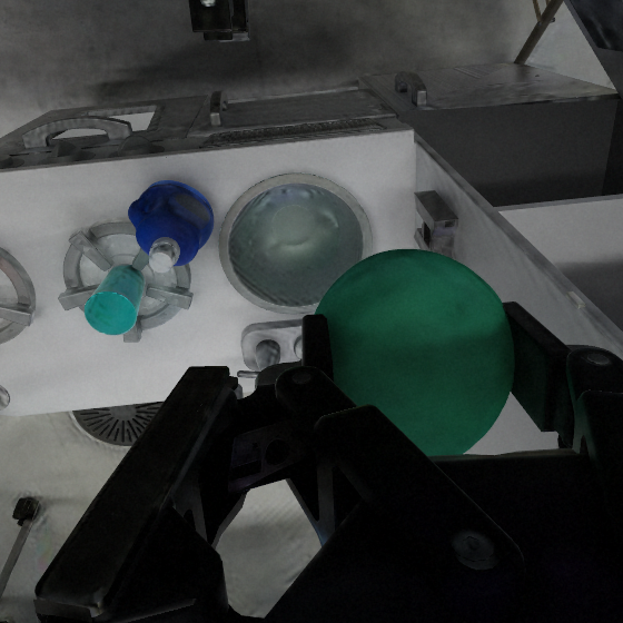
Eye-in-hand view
The z-distance from the camera to the spot at pixel x=76, y=339 is 613 mm.
The camera sees the sink bowl near x=283, y=228 at a depth of 625 mm.
The actual distance between the blue bottle near x=179, y=214 and the sink bowl near x=283, y=228 is close to 182 mm.
From where the picture was taken, the spot at pixel x=549, y=540 is about 80 mm away.
Comparing the blue bottle near x=179, y=214 and the spot at pixel x=89, y=389, the more distant object is the spot at pixel x=89, y=389.
From the lens, the teal cup near x=100, y=310 is about 532 mm away.
